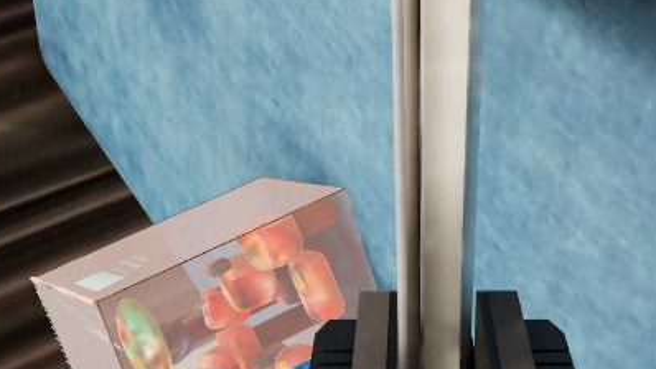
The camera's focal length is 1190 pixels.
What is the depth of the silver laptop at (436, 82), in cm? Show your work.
Real size ≈ 1.1 cm
Opposite edges: (392, 82), (481, 82)
Size in pixels = 481 - 392 = 89 px
Depth = focal length * real size / size in pixels = 1190 * 1.1 / 89 = 14.7 cm
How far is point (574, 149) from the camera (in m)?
0.342
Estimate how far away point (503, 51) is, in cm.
35.4
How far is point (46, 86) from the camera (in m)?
0.823
